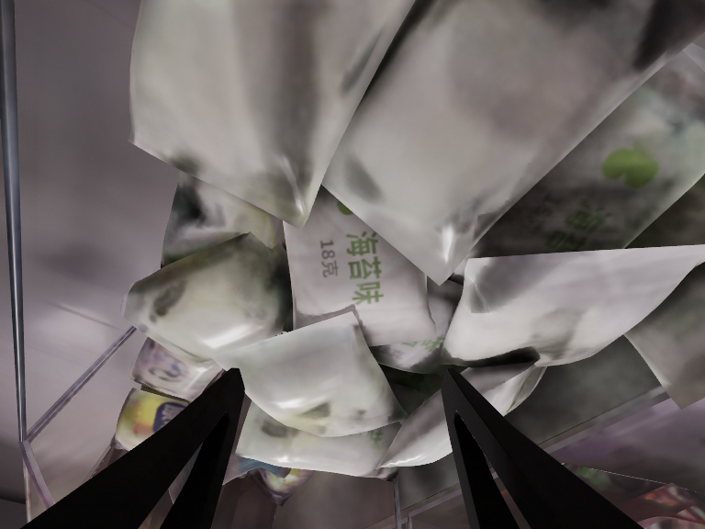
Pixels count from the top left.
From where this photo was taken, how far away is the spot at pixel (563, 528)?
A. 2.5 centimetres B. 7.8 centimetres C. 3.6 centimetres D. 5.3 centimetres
D. 5.3 centimetres
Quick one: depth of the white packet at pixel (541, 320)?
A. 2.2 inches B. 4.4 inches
B. 4.4 inches
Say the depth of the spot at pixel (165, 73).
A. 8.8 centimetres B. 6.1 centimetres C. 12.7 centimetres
A. 8.8 centimetres
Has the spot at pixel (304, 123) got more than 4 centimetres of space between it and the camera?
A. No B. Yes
B. Yes
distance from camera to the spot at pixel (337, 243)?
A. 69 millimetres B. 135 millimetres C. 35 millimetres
B. 135 millimetres
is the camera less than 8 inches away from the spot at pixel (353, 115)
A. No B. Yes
B. Yes
